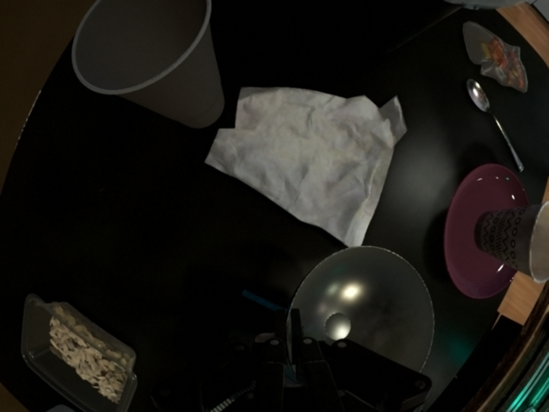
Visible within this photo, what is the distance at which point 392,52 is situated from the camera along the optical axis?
0.301m

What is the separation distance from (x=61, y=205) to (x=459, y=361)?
636 mm

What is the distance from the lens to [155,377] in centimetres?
31.1

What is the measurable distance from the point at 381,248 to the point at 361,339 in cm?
8.9

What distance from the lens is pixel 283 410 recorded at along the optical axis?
9.1 centimetres

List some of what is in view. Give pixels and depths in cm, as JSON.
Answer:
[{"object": "silver metal spoon", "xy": [471, 84], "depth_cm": 29.9}, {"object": "crumpled white napkin", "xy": [275, 129], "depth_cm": 29.9}, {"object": "purple plate", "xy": [479, 184], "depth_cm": 30.7}, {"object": "clear packet", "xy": [502, 60], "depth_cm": 27.8}, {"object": "tall grey cup", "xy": [119, 56], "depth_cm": 17.7}]

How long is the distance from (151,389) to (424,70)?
0.423m

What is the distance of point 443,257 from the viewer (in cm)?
31.1

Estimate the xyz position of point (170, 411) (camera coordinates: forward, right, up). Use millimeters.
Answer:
(87, -44, -86)

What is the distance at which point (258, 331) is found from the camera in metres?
0.310

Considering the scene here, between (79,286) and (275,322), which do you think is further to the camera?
(79,286)

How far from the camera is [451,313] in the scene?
0.314 metres

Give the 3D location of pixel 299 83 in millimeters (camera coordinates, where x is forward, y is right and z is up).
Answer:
(301, 30, 144)

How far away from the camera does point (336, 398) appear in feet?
0.295

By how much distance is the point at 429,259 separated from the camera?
0.311 m

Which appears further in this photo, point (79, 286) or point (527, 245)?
point (79, 286)

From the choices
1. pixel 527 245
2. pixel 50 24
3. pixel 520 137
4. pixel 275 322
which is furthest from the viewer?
pixel 520 137

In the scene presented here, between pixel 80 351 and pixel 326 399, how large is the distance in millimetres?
369
